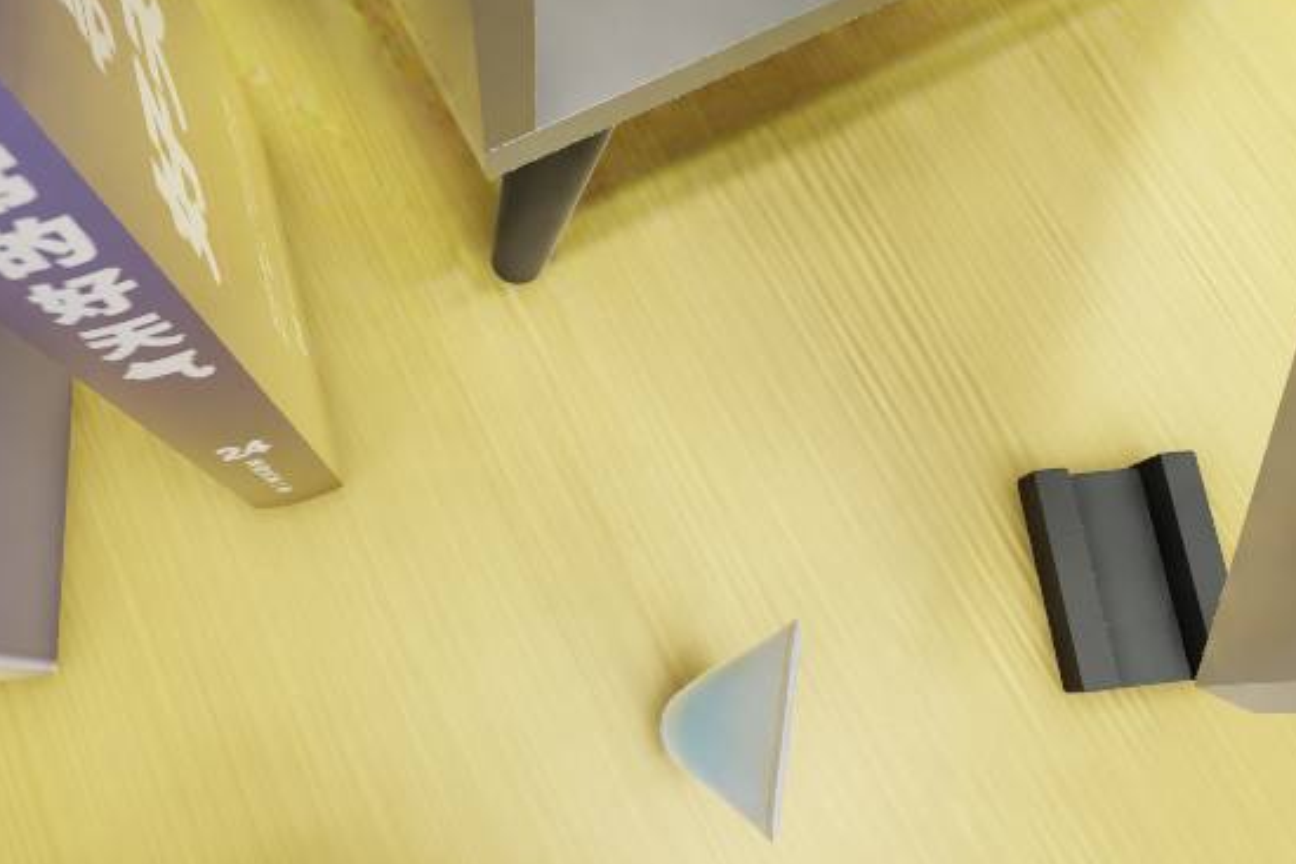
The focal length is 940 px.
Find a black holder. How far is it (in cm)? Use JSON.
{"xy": [1148, 573], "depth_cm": 35.7}
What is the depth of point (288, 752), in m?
0.346
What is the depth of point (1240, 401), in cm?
38.1
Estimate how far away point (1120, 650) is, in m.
0.350
